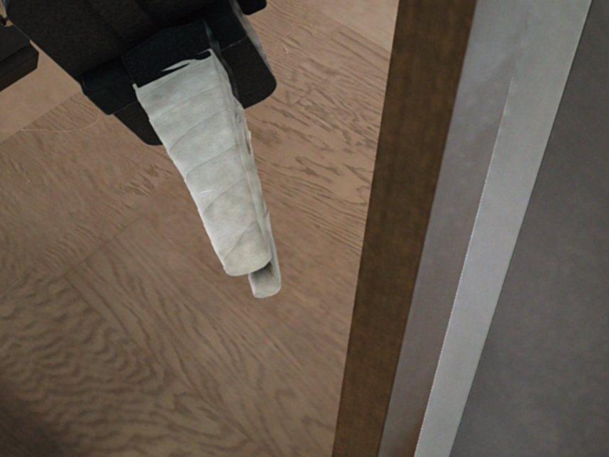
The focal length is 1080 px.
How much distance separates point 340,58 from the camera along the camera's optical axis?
145.4 centimetres

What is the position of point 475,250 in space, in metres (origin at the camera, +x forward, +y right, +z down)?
(0.417, 0.066, 0.008)

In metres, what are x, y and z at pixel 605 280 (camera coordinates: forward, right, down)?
(0.377, 0.105, 0.018)

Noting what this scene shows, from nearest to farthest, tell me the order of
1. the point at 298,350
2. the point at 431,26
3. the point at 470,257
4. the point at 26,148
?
the point at 470,257 → the point at 431,26 → the point at 298,350 → the point at 26,148

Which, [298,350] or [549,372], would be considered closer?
[549,372]

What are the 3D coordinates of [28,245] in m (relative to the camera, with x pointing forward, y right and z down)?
(1.229, -0.316, 0.019)

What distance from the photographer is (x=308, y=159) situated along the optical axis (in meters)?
1.333

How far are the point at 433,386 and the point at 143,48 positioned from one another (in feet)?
0.880

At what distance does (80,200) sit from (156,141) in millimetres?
951

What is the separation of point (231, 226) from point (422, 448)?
302mm

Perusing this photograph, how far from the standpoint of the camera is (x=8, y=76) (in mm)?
739

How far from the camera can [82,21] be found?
27.0 centimetres

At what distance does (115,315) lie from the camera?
1.172m

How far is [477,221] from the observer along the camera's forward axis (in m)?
0.405

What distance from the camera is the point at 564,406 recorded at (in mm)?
437

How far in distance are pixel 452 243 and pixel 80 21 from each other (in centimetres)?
45.3

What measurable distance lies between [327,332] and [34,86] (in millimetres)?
530

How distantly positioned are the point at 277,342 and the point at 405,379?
38.6cm

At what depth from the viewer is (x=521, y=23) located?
22.56 inches

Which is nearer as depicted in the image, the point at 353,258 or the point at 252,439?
the point at 252,439

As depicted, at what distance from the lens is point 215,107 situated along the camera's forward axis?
0.896 feet

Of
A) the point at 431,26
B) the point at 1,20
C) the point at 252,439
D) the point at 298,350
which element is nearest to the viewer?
the point at 431,26

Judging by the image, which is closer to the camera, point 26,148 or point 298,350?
point 298,350
